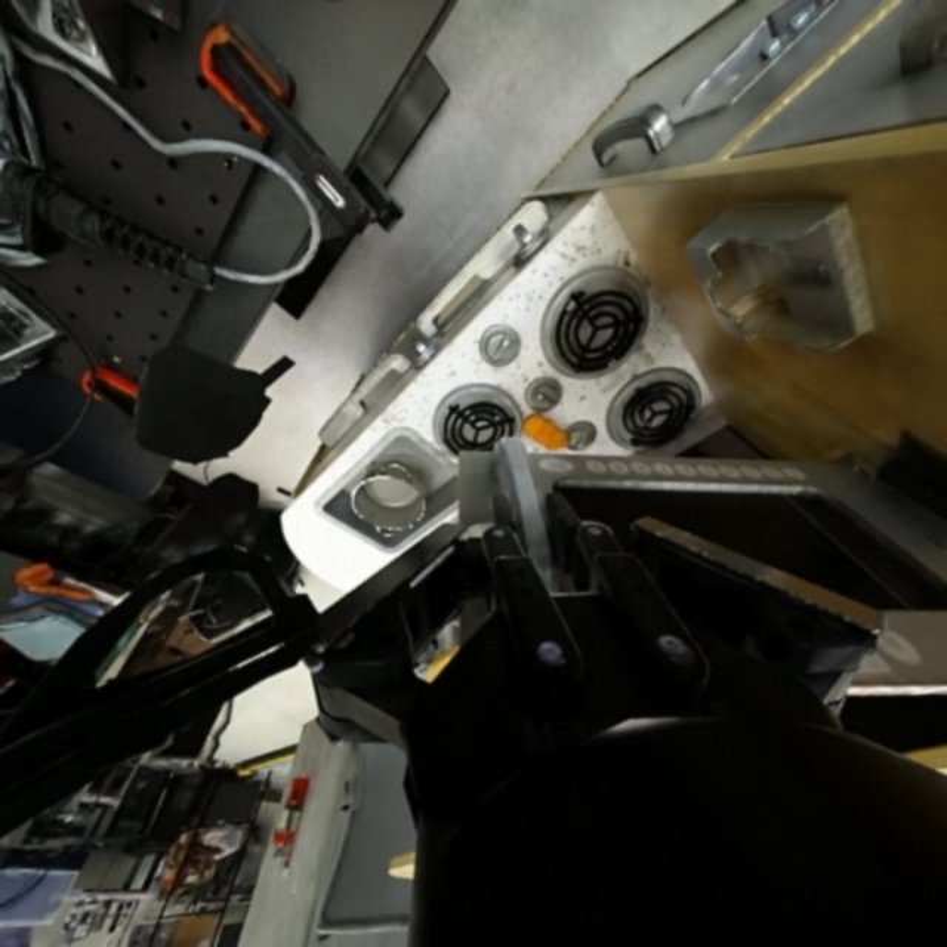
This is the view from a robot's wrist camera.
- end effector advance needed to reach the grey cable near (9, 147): 108 millimeters.
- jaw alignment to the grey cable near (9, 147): 293 millimeters to the left, 187 millimeters up.
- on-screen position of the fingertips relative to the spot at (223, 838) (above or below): Above.
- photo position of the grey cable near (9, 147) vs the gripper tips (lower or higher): Higher.
